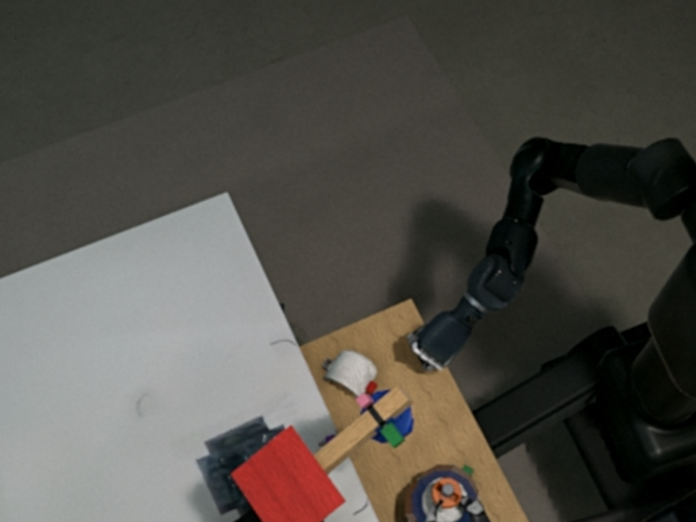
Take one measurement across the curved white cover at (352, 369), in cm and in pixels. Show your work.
Real size ≈ 6.6 cm
Edges: (344, 386), (360, 354)
Size in the image = sqrt((360 - 344)^2 + (386 - 354)^2) = 36 px
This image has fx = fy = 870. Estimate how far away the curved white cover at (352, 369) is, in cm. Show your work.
Depth = focal length * real size / size in the image = 870 * 6.6 / 36 = 159.5 cm
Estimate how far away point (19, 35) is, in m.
2.751
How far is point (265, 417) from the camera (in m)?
1.486
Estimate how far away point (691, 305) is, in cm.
120.0
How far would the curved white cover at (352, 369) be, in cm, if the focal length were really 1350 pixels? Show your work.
Depth = focal length * real size / size in the image = 1350 * 6.6 / 36 = 247.5 cm
